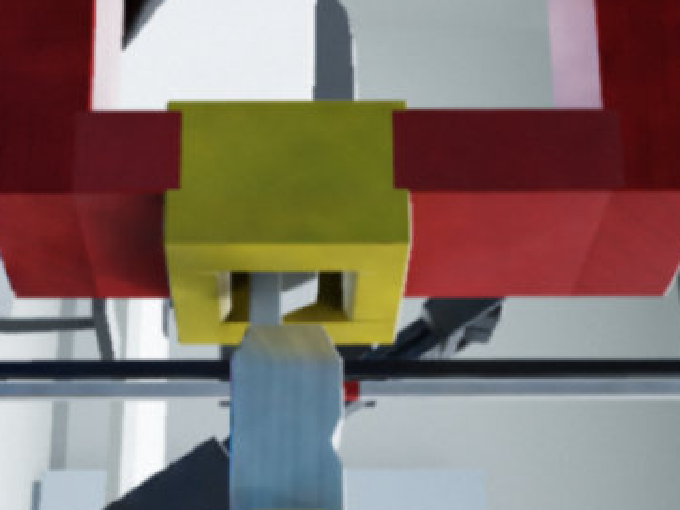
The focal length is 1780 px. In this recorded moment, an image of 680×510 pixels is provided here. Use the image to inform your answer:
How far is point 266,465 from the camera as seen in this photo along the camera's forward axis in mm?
185

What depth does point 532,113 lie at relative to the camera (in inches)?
7.58

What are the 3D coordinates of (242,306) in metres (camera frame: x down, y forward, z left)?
(0.006, 0.206, 0.011)

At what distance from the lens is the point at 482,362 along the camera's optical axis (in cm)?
32.1

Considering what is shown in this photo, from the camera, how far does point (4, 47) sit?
19.4 centimetres

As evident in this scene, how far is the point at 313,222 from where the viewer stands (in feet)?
0.612

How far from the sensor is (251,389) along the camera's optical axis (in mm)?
188

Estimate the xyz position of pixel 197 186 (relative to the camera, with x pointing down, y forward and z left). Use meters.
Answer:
(-0.007, 0.188, 0.015)

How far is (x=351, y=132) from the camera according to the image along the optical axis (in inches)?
7.52

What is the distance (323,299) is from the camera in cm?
20.6

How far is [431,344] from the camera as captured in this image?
41.39 inches
